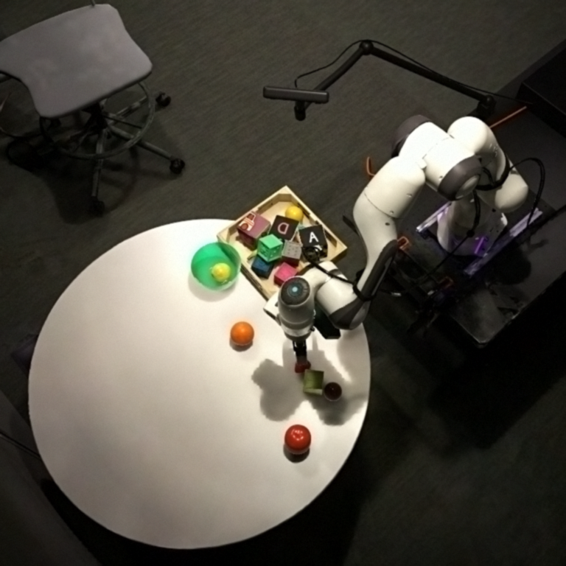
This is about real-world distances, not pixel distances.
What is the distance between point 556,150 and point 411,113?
114.7 cm

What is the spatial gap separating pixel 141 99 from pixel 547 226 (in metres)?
1.996

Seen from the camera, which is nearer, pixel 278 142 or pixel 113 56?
pixel 113 56

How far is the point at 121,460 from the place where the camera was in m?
1.892

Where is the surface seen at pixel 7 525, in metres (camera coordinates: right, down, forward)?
(-0.566, 0.498, 1.400)

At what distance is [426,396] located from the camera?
2.689 metres

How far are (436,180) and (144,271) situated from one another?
3.409 feet

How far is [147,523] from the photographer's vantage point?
5.963ft

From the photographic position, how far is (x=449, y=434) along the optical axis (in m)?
2.620

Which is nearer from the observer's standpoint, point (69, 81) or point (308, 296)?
point (308, 296)

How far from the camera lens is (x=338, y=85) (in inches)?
133.46

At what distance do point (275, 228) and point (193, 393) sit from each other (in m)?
0.558

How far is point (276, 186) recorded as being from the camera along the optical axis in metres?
3.149

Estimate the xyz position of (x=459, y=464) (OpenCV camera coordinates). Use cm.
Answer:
(66.4, 68.3, 256.9)

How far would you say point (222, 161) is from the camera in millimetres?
3225

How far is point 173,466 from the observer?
74.04 inches
